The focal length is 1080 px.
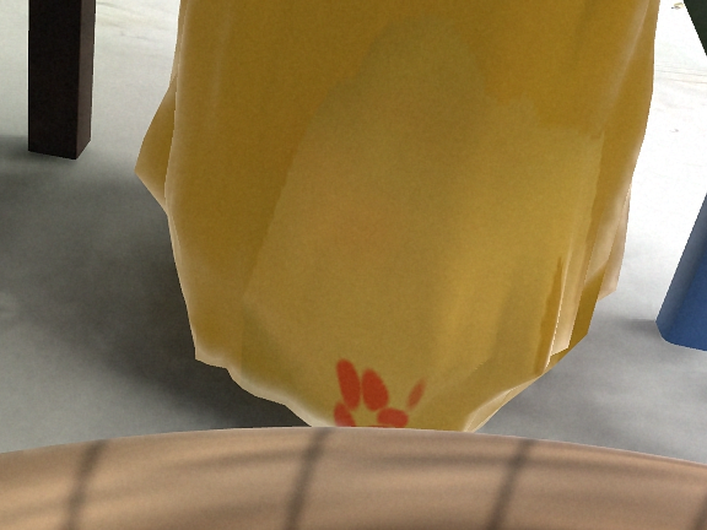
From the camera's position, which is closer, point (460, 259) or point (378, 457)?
point (378, 457)

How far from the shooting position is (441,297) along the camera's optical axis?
0.332 m

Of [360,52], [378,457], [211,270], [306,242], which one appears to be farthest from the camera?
[211,270]

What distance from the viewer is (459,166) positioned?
32.1 cm

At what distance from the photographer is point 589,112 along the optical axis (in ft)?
1.060

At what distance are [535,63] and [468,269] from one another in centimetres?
6.5

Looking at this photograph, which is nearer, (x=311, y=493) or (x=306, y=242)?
(x=311, y=493)

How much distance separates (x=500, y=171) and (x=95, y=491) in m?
0.176

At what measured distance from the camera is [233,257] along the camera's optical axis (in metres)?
0.377

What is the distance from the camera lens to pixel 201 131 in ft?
1.241

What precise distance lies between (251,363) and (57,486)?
0.229 metres

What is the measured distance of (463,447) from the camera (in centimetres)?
22.0

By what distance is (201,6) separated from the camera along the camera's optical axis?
14.64 inches

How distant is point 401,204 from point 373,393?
2.84 inches

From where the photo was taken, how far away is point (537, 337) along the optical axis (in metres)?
0.341

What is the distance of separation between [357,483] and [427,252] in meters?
0.135

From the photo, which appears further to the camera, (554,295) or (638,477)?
(554,295)

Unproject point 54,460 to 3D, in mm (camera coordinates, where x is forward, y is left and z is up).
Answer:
(186, 52, -34)

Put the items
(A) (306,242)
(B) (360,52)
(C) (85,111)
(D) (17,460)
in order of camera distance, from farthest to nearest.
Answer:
(C) (85,111) → (A) (306,242) → (B) (360,52) → (D) (17,460)

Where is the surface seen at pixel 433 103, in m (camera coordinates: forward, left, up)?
(0.319, -0.024, 0.048)

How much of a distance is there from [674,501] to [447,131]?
13.5cm

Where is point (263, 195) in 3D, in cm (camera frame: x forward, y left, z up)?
(35.9, 3.0, 2.3)

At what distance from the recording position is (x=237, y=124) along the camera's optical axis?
1.182 feet
